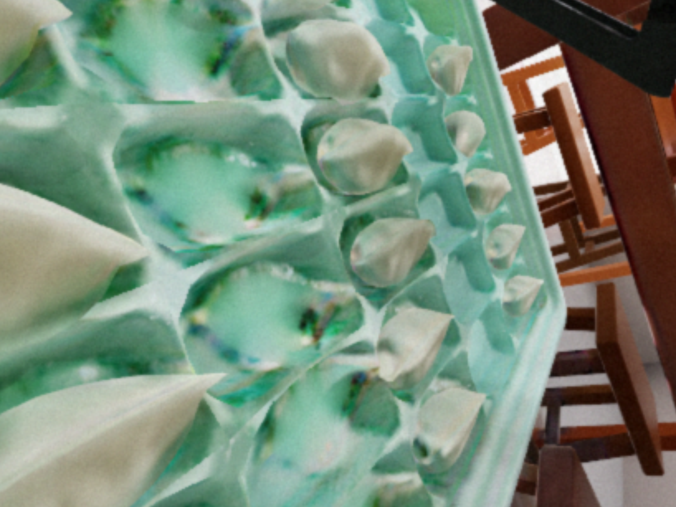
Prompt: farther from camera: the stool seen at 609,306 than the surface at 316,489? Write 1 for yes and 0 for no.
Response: 1

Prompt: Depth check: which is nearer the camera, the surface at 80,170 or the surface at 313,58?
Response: The surface at 80,170.

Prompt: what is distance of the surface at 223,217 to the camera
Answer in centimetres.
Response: Somewhere near 13.3 centimeters.

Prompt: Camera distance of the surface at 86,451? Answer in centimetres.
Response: Roughly 7.1 centimeters.

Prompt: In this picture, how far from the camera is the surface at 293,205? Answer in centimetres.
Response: Depth: 14.5 centimeters.

